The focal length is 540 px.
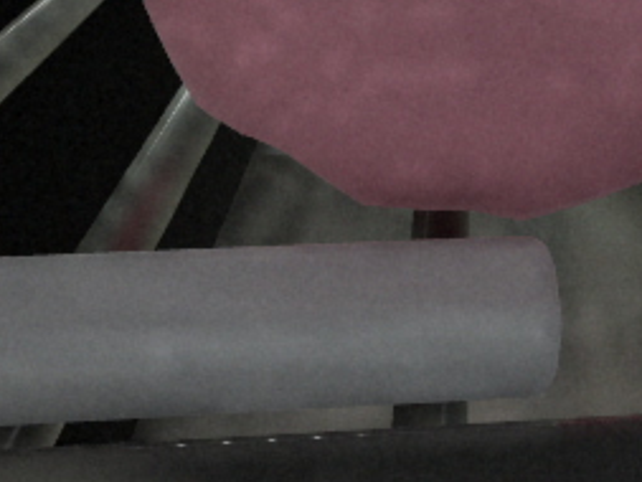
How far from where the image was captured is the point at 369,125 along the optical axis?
0.260 feet

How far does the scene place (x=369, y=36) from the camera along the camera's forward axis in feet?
0.221

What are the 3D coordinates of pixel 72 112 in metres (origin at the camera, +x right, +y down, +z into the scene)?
(-0.097, -0.058, 0.281)

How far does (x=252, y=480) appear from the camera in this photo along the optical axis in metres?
0.087

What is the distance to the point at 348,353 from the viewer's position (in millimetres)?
77

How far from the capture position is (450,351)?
7.3 centimetres

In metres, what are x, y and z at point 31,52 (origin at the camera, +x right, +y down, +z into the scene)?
(-0.082, -0.061, 0.204)

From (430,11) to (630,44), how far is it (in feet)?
0.086

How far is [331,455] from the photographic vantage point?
85mm

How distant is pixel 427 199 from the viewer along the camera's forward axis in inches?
3.68

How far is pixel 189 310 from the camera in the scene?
0.280 feet

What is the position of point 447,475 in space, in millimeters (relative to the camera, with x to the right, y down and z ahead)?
(19, 32, 78)

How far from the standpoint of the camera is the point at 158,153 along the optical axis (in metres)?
0.148
